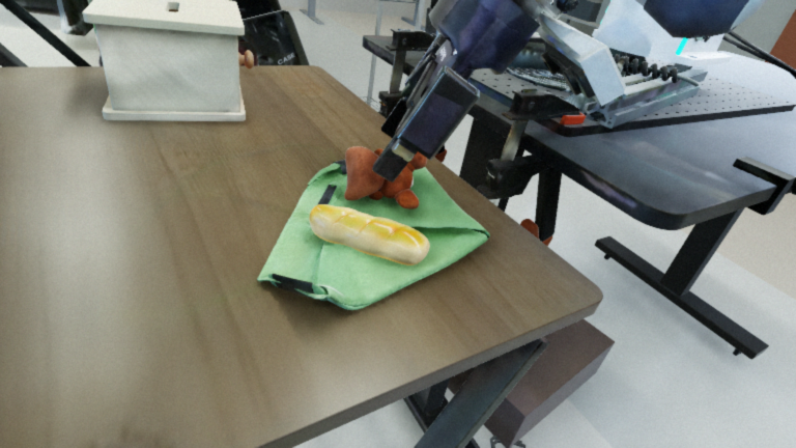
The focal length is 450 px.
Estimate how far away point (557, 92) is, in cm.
60.6
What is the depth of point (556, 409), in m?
1.130
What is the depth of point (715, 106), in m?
0.676
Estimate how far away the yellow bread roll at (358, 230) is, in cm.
35.9
